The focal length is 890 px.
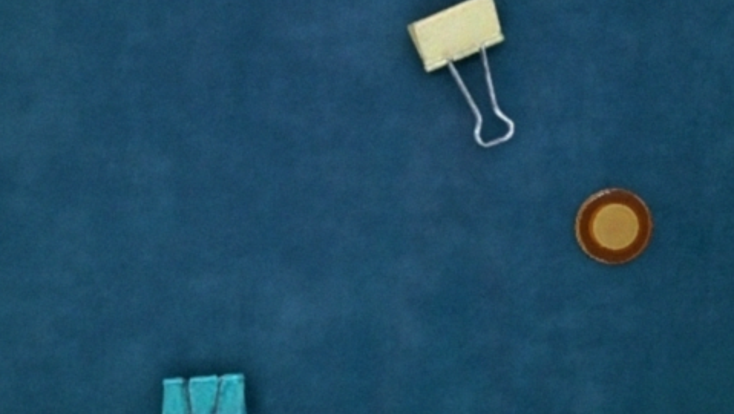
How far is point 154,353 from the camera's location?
0.352m

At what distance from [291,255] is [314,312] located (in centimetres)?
2.5

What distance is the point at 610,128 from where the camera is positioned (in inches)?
14.31

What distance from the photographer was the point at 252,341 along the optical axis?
0.355m

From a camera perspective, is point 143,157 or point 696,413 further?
point 696,413

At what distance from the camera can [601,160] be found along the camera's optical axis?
36.4cm

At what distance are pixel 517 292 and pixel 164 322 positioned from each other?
14.2cm

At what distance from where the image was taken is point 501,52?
359 millimetres

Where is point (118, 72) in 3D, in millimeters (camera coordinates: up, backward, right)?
(53, -347, -98)

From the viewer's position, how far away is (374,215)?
1.172 feet

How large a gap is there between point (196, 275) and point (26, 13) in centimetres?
12.2

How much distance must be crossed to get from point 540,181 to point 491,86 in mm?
43

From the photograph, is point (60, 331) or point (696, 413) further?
point (696, 413)

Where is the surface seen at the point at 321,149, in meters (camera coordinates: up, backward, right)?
(0.023, -0.354, -0.018)

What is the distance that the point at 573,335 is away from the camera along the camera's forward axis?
366 mm

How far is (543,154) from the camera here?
362mm

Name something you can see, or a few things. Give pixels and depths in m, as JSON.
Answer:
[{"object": "yellow binder clip", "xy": [445, 32], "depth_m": 0.345}, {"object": "teal binder clip", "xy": [196, 393], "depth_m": 0.346}]
